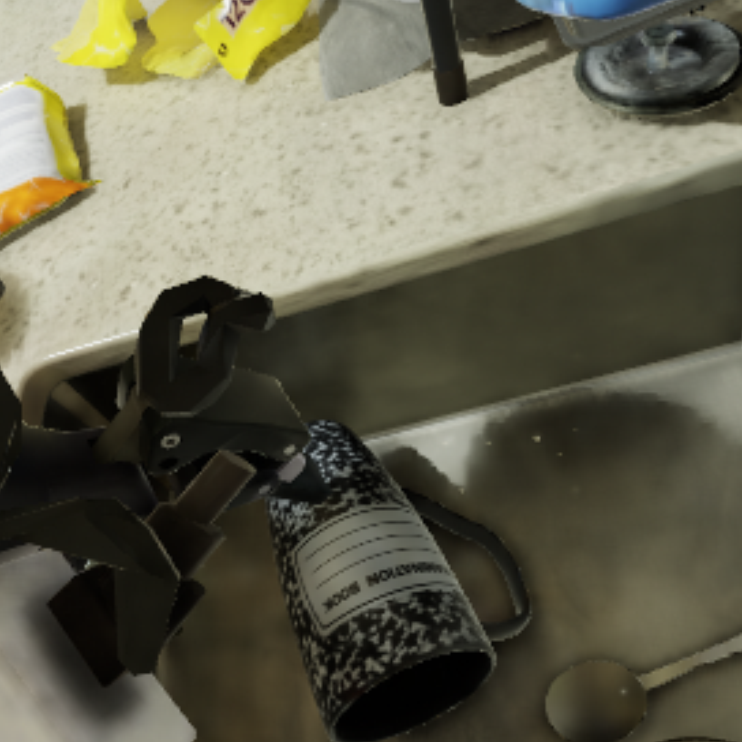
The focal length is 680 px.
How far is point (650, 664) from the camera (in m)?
0.340
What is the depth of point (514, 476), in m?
0.413
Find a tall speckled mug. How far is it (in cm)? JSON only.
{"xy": [380, 587], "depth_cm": 31.0}
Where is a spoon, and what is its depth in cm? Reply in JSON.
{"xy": [574, 713], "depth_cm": 33.3}
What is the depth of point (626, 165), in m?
0.317
